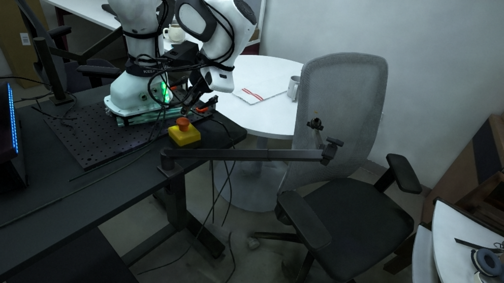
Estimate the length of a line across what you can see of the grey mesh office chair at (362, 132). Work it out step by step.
True span ≈ 85.5 cm
Opposite edges: (320, 265), (386, 60)
Span in the image = √((386 - 320)² + (265 - 60)²) = 215 px
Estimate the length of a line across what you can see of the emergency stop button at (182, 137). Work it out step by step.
True span ≈ 8.8 cm
Opposite edges: (173, 145), (194, 127)
Span in the image = √((194 - 173)² + (145 - 127)²) = 28 px
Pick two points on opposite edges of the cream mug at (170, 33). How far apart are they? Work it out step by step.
True span ≈ 14.3 cm
Opposite edges: (163, 33), (184, 33)
Span in the image = 184 - 163 = 21 px
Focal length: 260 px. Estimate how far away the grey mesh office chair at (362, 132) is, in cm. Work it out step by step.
Depth = focal length × true span / span in the image = 260 × 85.5 / 215 = 103.4 cm
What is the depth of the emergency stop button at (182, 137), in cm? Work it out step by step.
Depth = focal length × true span / span in the image = 260 × 8.8 / 28 = 81.7 cm
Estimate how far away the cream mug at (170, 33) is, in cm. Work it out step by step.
Depth = focal length × true span / span in the image = 260 × 14.3 / 21 = 177.0 cm
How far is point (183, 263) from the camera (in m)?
1.36
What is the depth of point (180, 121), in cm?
78.8
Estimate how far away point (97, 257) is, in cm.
116.6
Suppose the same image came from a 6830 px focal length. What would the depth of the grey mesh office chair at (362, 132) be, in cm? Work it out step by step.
Depth = focal length × true span / span in the image = 6830 × 85.5 / 215 = 2716.1 cm
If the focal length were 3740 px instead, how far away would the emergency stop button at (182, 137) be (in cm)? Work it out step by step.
Depth = focal length × true span / span in the image = 3740 × 8.8 / 28 = 1175.4 cm
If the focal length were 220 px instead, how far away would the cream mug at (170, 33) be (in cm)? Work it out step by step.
Depth = focal length × true span / span in the image = 220 × 14.3 / 21 = 149.8 cm
